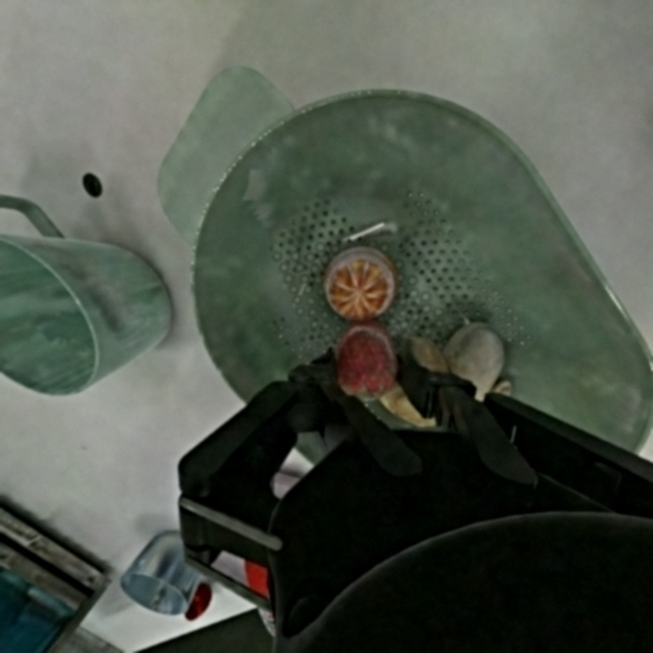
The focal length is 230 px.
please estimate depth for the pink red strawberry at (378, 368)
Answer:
about 6.2 inches
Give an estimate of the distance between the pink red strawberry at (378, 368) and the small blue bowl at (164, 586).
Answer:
about 22.5 inches
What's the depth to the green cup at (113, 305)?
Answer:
about 6.8 inches
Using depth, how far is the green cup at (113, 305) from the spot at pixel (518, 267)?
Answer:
about 10.9 inches
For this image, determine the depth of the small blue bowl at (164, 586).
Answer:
about 15.3 inches
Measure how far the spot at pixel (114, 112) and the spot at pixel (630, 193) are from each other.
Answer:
about 15.5 inches
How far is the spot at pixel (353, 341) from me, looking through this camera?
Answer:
about 6.5 inches
